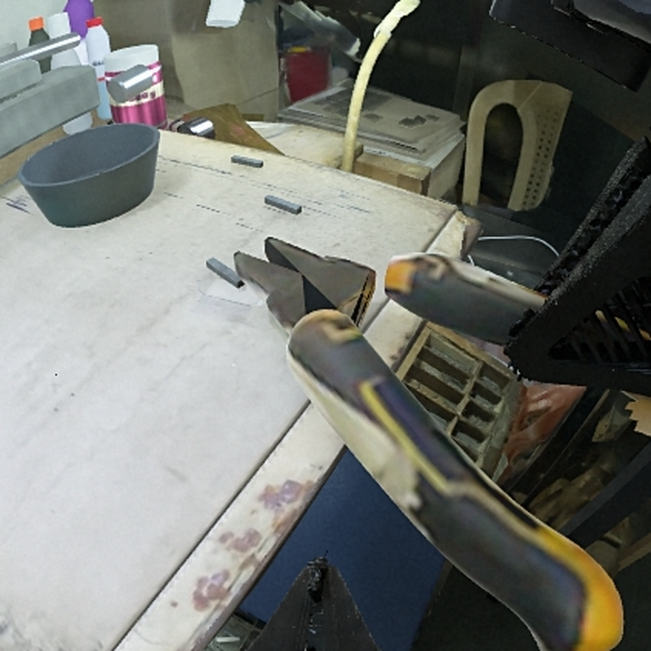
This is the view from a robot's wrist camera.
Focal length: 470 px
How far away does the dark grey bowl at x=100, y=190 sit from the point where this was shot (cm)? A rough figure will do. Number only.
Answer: 23
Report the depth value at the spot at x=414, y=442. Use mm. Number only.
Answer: 102
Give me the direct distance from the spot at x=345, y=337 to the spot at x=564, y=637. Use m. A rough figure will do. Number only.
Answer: 0.09
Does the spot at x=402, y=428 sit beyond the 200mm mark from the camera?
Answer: no
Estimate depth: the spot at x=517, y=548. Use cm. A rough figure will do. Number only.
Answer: 8
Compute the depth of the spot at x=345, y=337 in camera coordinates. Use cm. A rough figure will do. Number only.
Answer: 13
